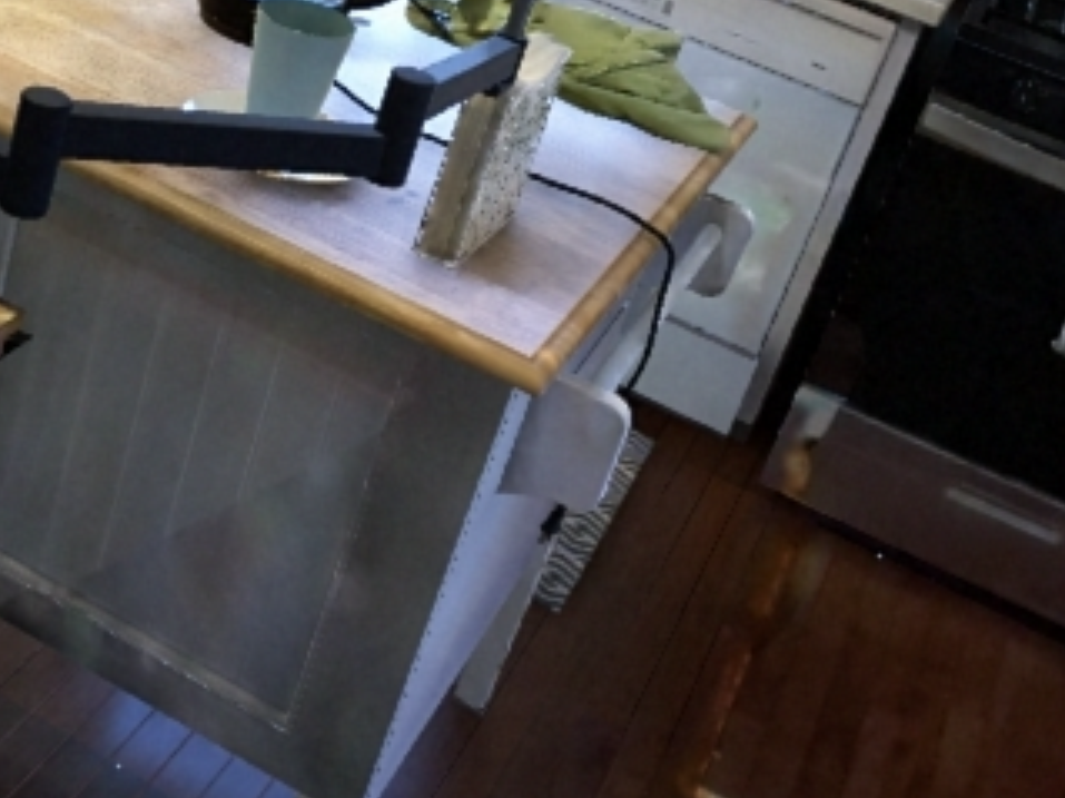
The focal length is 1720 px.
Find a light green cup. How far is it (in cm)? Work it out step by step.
Pixel: (298, 61)
Edge pixels: (251, 52), (339, 63)
Apparent span = sqrt((339 - 251)^2 + (63 - 52)^2) = 89 px
Real span ≈ 7.7 cm
Depth = focal length * real span / apparent span = 1720 * 7.7 / 89 = 148.8 cm
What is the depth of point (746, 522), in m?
2.927
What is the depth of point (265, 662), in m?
1.551
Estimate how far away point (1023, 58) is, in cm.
260.9
